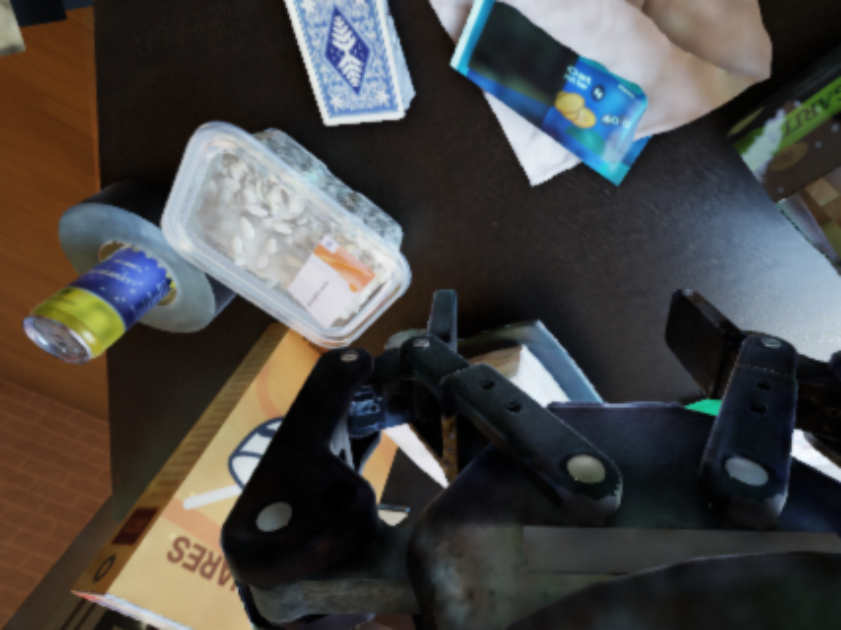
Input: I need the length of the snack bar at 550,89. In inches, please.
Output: approx. 5.6 inches
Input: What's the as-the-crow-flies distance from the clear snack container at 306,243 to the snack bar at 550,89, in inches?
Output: approx. 8.2 inches
